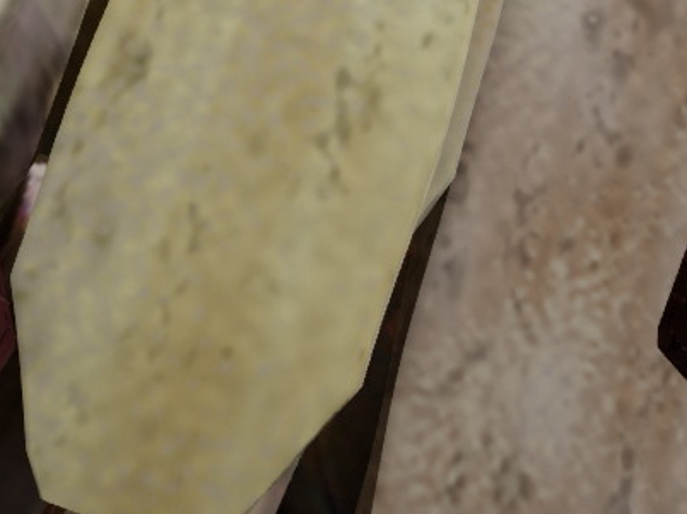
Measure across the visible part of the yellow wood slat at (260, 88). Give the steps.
Physical span ≈ 8.1 cm
Opposite edges: (95, 32), (440, 149)
Span in the image = √((440 - 95)² + (149 - 32)²) = 364 px
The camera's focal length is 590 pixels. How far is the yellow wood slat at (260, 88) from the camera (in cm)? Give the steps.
Depth = focal length × physical span / span in the image = 590 × 8.1 / 364 = 13.1 cm
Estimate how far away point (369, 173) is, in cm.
12.5
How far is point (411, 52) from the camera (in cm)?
13.1
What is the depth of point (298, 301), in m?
0.120
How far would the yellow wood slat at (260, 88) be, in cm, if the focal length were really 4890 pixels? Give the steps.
Depth = focal length × physical span / span in the image = 4890 × 8.1 / 364 = 108.8 cm
